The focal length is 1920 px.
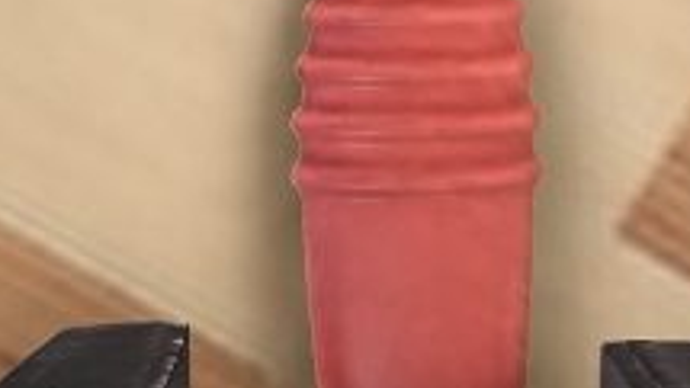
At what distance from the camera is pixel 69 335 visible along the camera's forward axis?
0.166 metres

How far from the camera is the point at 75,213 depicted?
0.197 meters

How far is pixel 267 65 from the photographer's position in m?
0.194

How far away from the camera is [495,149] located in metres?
0.180

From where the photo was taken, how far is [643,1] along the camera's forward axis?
19.3 centimetres

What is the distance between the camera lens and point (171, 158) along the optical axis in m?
0.196

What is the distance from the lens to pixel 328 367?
18.5cm

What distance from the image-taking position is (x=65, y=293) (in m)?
0.198

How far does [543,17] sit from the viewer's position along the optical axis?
0.193 m

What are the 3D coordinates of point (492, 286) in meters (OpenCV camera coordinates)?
(0.014, 0.009, 0.181)
